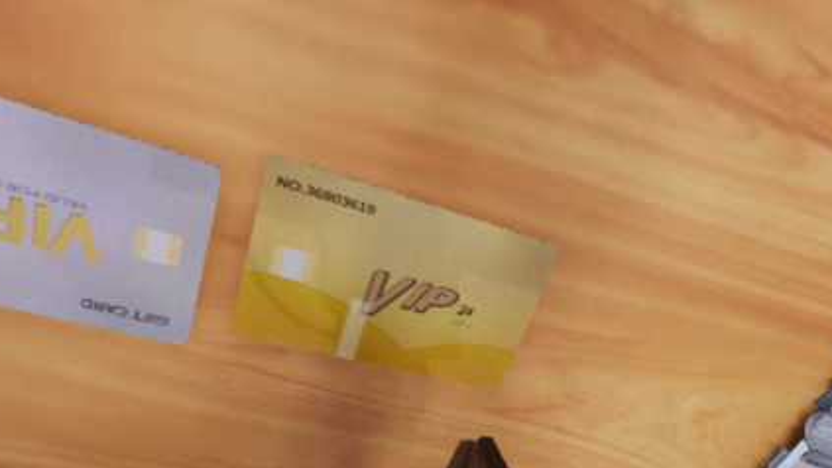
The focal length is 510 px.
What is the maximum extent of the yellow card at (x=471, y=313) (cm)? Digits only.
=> 8.6
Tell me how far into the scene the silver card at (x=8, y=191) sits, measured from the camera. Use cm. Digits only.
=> 12.3
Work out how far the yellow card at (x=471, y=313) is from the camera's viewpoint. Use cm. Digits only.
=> 15.8
